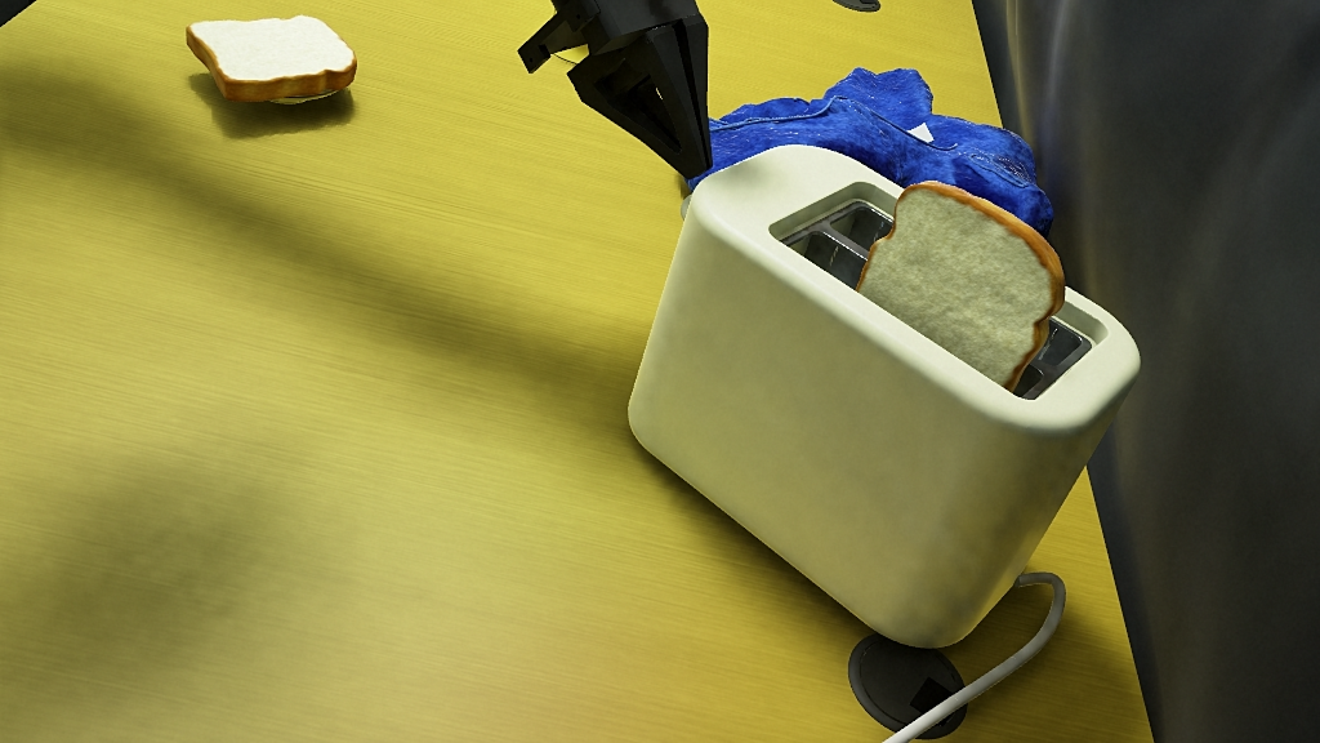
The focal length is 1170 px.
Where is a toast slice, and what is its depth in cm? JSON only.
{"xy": [267, 47], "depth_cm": 83.8}
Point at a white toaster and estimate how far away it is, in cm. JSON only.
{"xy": [958, 507], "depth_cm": 53.0}
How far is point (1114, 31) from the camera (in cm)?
72.1
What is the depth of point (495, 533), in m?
0.60
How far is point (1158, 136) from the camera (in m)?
0.66
